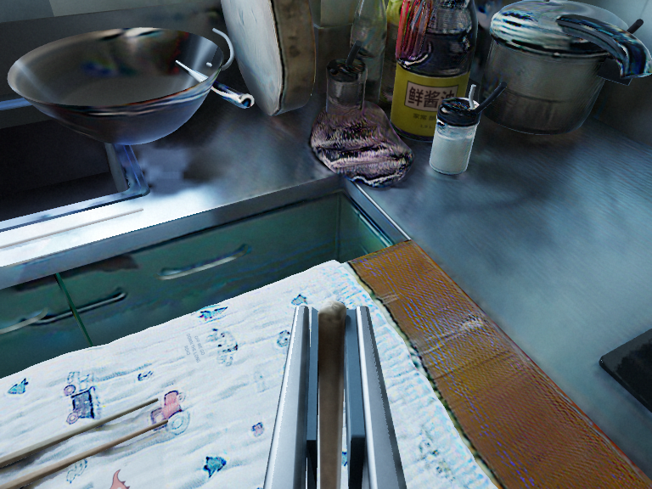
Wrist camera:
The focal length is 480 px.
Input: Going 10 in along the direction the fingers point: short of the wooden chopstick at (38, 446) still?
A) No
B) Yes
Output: A
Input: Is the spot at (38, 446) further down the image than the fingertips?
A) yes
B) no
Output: A
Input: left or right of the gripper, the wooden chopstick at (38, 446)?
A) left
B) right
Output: A
